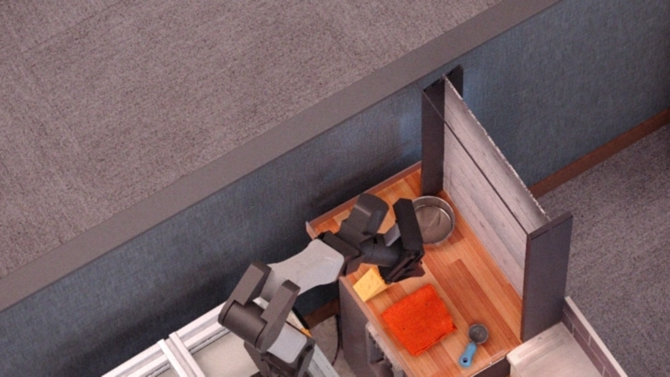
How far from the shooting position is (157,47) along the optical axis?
546.1 centimetres

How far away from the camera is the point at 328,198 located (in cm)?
470.9

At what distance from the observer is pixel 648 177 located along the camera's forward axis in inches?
207.49

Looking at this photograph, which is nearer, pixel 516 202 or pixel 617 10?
pixel 516 202

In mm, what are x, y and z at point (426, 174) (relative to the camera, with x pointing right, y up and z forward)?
(166, 26, 4538)

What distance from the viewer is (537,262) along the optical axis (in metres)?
4.22

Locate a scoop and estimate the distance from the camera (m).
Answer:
[477,332], 4.504 m

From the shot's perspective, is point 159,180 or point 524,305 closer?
point 524,305

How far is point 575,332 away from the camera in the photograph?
447.2cm

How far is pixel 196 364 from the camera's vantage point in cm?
450.3

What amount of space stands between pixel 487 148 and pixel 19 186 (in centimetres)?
141.9

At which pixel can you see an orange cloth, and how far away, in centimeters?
(419, 318), 451.8 centimeters

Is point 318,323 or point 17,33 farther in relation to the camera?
point 17,33

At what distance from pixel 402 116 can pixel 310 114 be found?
0.21 m

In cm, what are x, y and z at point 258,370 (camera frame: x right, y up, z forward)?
(-14.0, -33.2, 453.7)

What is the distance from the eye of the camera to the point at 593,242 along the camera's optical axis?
5.21 meters

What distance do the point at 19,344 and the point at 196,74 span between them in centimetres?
111.8

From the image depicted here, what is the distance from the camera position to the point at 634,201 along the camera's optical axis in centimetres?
524.6

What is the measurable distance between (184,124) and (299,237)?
68.8cm
